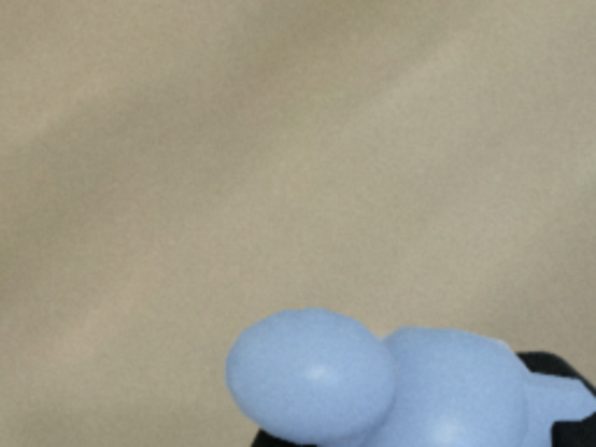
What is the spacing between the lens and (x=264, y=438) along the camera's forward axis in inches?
2.83

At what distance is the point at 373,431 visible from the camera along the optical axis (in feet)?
0.22

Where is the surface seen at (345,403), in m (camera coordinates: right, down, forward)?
(0.002, 0.009, 0.063)

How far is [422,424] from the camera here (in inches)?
2.58

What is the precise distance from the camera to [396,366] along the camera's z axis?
0.07 metres

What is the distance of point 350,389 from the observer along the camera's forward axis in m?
0.06

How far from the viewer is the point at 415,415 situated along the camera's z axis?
66mm

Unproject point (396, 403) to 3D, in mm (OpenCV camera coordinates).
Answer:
(5, 10, 66)

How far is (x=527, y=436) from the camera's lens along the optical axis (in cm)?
6.7

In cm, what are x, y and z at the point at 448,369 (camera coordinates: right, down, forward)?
(0.8, 0.8, 6.7)

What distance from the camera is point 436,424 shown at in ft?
0.21

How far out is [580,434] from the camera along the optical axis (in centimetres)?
6.5
